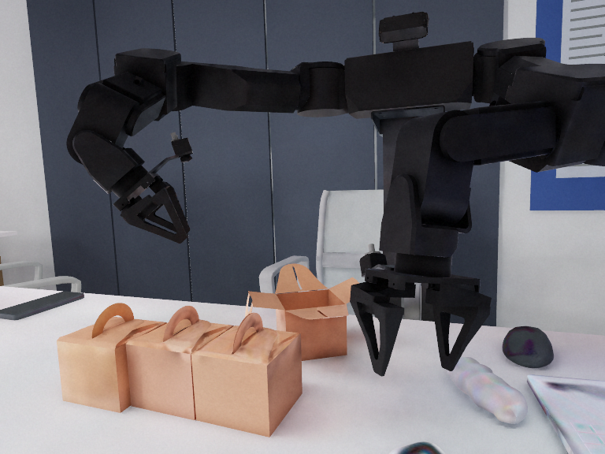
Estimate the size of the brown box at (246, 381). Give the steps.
True size ≈ 12.5 cm
Endpoints: (245, 316), (248, 432)
Size in pixels = sqrt((248 - 245)^2 + (432 - 316)^2) = 116 px
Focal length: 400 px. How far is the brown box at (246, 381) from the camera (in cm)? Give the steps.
Depth = focal length * true size / size in pixels = 400 * 12.5 / 116 = 43.1 cm
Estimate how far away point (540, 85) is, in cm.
43.8
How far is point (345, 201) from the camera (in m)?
1.956
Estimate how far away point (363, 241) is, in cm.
190.5
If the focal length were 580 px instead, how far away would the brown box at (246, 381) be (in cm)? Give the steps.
Depth = focal length * true size / size in pixels = 580 * 12.5 / 116 = 62.5 cm
